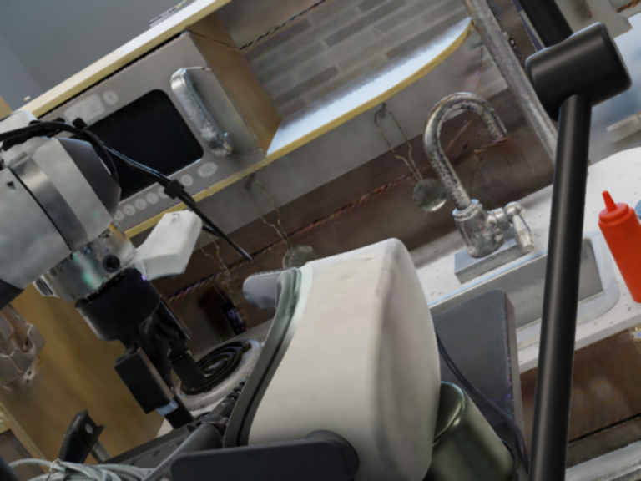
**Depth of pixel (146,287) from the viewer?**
Pixel (146,287) has a depth from the camera of 1.04 metres.

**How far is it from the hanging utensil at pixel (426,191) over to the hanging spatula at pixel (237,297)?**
The 3D distance between the hanging utensil at pixel (426,191) and the hanging spatula at pixel (237,297) comes to 0.29 metres.

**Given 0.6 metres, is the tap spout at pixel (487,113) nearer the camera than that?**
no

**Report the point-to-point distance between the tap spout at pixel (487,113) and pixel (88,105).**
The distance of the tap spout at pixel (487,113) from pixel (88,105) is about 0.45 metres.

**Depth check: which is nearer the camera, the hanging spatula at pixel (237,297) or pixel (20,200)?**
Out of the hanging spatula at pixel (237,297) and pixel (20,200), closest to the camera is pixel (20,200).

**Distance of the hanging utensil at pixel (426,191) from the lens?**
The picture puts the hanging utensil at pixel (426,191) at a depth of 1.31 metres.

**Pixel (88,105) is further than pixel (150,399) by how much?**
The depth gap between pixel (150,399) and the farther pixel (88,105) is 0.19 metres.

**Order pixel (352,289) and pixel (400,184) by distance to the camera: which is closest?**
Between pixel (352,289) and pixel (400,184), the one more in the foreground is pixel (352,289).

